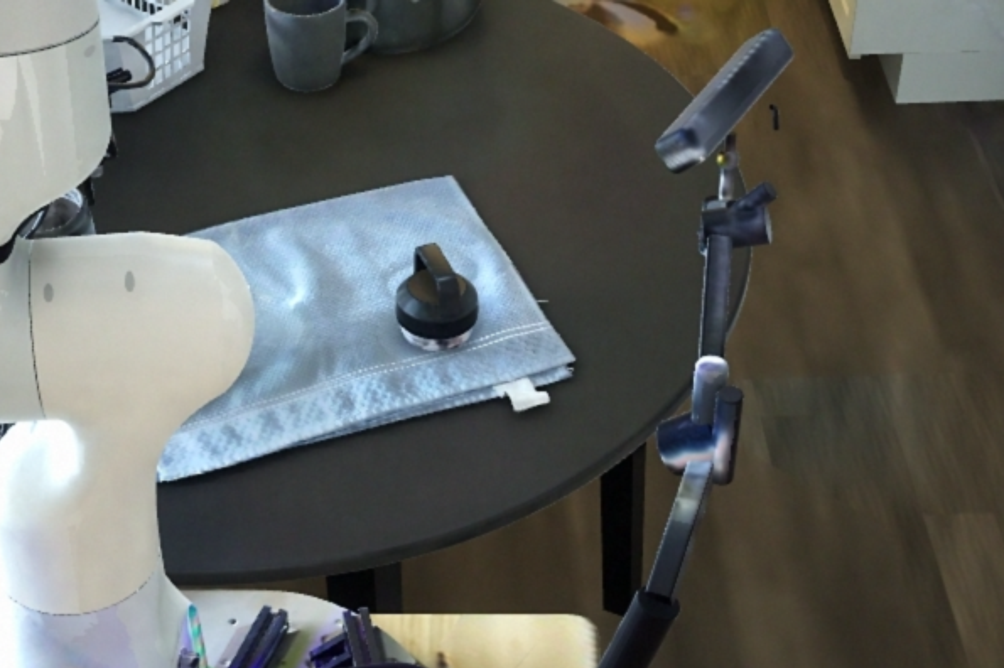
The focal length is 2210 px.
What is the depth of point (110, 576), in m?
1.412
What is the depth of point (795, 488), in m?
3.042
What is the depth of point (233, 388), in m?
2.020
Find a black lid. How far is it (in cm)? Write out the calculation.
Position in the image: (431, 312)
Endpoints: (400, 283), (477, 318)
Span in pixels = √((477 - 400)² + (318 - 283)²) = 85 px
True span ≈ 7.9 cm
Distance from the camera = focal length · true span / span in pixels = 2210 · 7.9 / 85 = 205.4 cm
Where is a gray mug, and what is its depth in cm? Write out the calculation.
Position in the image: (316, 43)
Endpoints: (268, 45), (370, 45)
Span in pixels = 370 - 268 = 102 px
True span ≈ 11.1 cm
Distance from the camera = focal length · true span / span in pixels = 2210 · 11.1 / 102 = 240.5 cm
